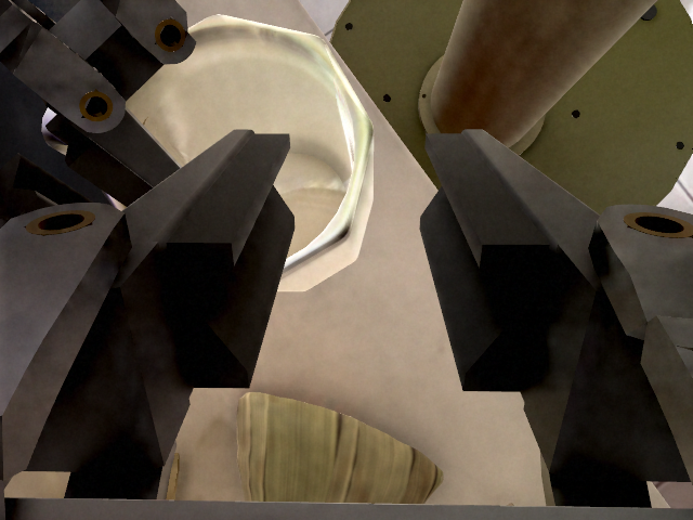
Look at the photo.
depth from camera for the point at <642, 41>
around 76.5 cm
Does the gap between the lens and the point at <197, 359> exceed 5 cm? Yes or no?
yes
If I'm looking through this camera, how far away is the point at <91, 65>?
around 9.4 cm
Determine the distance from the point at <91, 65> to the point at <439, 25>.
around 78.1 cm
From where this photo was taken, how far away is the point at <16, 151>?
around 29.6 cm
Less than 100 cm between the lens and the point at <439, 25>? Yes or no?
yes
